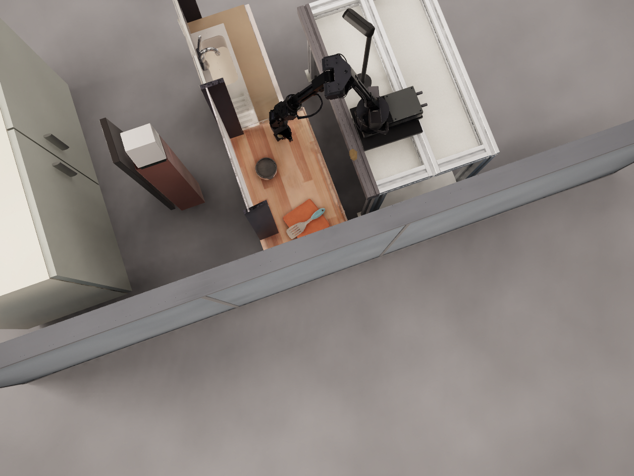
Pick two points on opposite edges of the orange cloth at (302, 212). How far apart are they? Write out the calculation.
Real size ≈ 10.8 cm
Endpoints: (286, 224), (314, 204)
Size in pixels = √((314 - 286)² + (224 - 204)²) = 34 px
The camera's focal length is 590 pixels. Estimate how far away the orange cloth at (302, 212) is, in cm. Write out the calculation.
Depth = focal length × real size / size in pixels = 590 × 10.8 / 34 = 187.4 cm
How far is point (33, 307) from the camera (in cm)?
191.0
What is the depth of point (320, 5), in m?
1.900
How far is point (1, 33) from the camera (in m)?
1.856
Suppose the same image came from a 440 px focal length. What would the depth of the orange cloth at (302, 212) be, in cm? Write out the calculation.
Depth = focal length × real size / size in pixels = 440 × 10.8 / 34 = 139.8 cm
